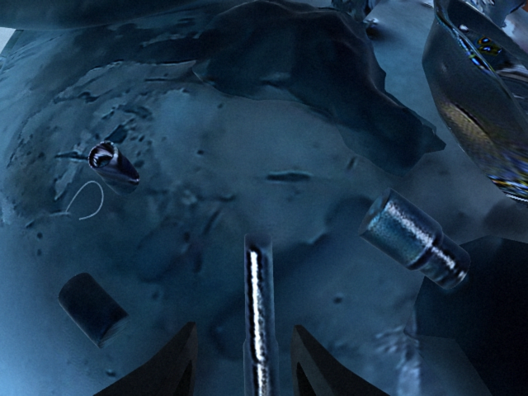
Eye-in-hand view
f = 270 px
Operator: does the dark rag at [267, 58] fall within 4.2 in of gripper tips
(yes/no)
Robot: no
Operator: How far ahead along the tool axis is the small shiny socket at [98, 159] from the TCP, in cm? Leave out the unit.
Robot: 4.9
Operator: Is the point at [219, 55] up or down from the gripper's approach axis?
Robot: up
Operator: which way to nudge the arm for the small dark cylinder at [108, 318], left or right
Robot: left
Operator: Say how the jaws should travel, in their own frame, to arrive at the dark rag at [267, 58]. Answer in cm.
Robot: right by 1.5; up by 11.7; forward by 10.0
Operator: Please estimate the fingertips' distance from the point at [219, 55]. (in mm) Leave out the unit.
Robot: 161
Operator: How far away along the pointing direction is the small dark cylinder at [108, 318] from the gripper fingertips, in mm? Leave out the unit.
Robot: 6
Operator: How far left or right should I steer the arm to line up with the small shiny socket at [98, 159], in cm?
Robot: left by 7.5
